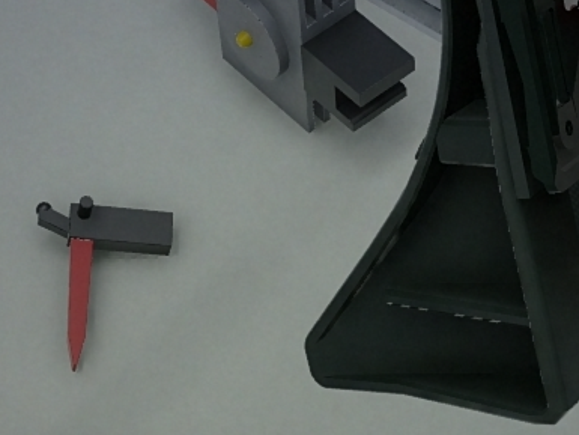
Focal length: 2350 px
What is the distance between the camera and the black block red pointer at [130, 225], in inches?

It's 33.1 inches away.

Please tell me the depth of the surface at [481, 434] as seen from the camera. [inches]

Roughly 31.2 inches.

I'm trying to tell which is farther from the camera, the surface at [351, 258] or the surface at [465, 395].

The more distant is the surface at [351, 258].

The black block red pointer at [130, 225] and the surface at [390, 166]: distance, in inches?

It comes to 3.9 inches.

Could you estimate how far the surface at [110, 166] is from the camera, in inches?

34.5 inches.

